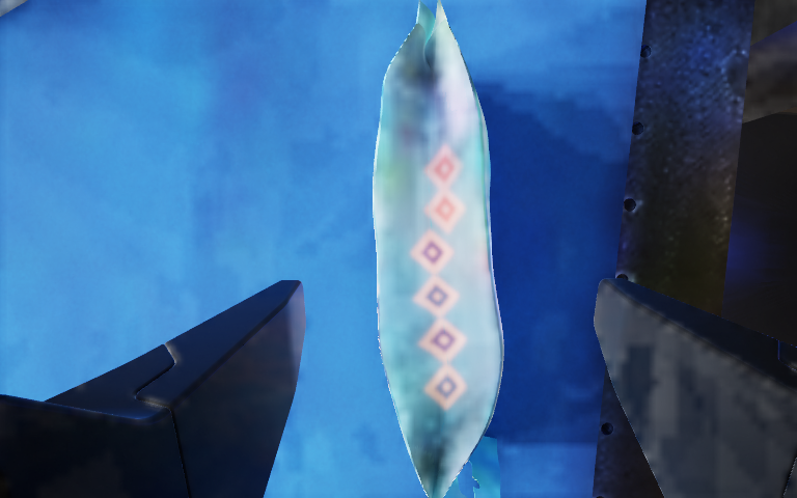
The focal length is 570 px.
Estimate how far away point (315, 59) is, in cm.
22.2
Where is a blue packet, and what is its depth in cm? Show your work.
Position in the image: (448, 272)
Endpoints: (376, 252), (491, 247)
Span in pixels = √((491 − 376)² + (252 − 247)²) = 115 px
True span ≈ 3.0 cm
Distance = focal length × true span / span in pixels = 570 × 3.0 / 115 = 14.9 cm
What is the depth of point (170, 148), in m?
0.226
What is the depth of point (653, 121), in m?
0.223
